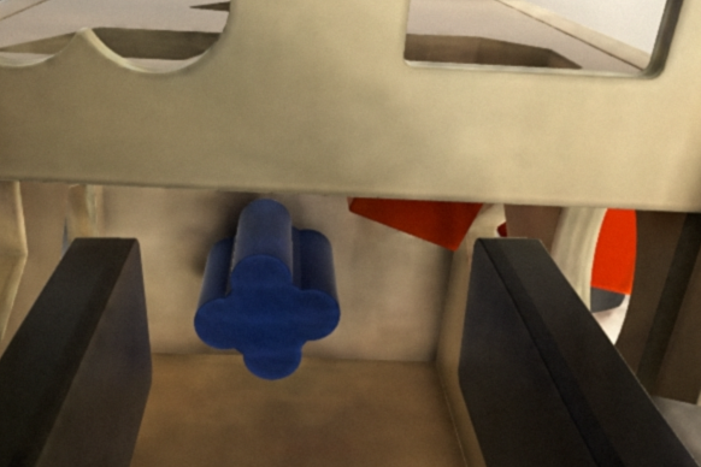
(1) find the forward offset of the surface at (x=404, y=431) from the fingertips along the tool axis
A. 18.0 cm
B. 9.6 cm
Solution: B
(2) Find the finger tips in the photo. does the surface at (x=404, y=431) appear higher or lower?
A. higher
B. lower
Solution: B
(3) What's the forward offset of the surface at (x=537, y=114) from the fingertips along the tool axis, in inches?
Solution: 0.7 in
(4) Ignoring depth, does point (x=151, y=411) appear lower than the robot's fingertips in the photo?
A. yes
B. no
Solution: A
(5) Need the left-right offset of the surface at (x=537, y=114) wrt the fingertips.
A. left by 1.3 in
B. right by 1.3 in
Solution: B
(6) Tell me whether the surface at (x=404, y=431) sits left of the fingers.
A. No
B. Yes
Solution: A
